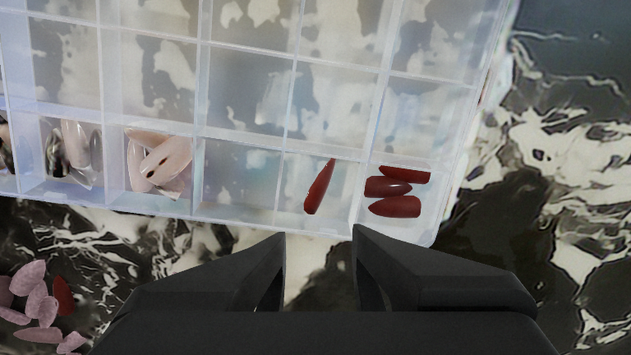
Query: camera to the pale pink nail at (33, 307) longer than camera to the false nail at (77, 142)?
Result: yep
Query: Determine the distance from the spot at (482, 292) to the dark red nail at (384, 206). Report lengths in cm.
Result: roughly 10.2 centimeters
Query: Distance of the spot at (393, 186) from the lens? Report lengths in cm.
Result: roughly 16.0 centimeters
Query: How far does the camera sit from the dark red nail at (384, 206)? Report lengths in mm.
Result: roughly 163 millimeters
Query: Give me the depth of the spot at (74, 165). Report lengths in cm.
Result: roughly 15.3 centimeters
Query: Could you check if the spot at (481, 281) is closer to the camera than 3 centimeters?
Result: nope
